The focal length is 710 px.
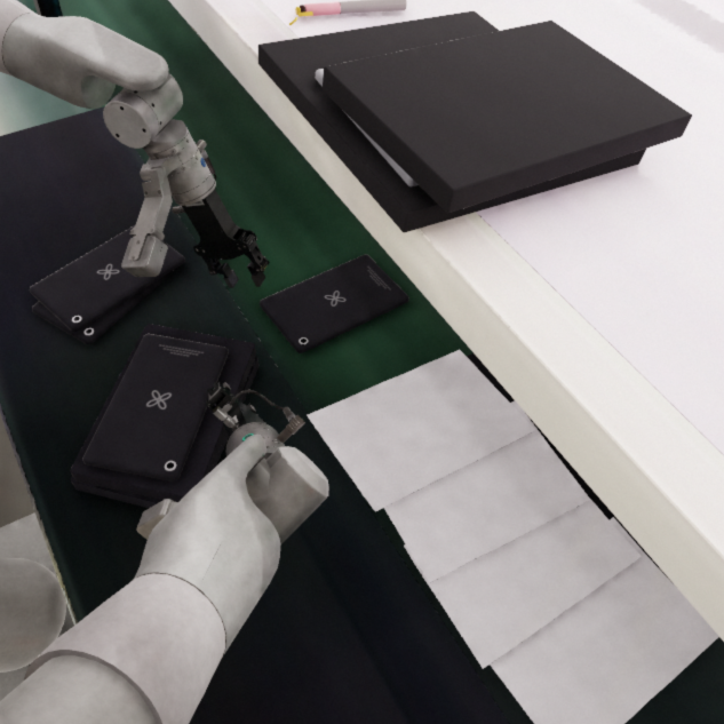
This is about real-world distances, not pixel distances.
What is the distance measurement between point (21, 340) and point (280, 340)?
0.38 meters

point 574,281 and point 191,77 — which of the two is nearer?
point 574,281

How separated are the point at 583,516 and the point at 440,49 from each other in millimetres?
536

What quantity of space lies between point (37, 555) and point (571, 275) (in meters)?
1.21

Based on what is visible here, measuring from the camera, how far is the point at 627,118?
549 millimetres

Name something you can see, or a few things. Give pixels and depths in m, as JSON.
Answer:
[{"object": "small tablet", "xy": [316, 315], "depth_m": 1.089}, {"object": "white sheet", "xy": [415, 453], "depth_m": 0.870}]

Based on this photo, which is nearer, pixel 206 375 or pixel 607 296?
pixel 607 296

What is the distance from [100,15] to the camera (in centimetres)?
163.7

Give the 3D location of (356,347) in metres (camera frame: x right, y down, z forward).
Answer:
(-0.009, -0.022, 1.067)

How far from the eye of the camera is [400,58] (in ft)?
1.87

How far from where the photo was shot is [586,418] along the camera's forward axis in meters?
0.43

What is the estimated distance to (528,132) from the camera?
0.52 metres

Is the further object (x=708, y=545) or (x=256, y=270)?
(x=256, y=270)

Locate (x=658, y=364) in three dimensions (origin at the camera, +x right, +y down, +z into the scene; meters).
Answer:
(0.188, 0.001, 0.453)

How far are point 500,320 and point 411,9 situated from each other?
17.29 inches

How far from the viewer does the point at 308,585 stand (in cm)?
83.0

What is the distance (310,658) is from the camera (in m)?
0.78

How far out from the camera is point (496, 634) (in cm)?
73.9
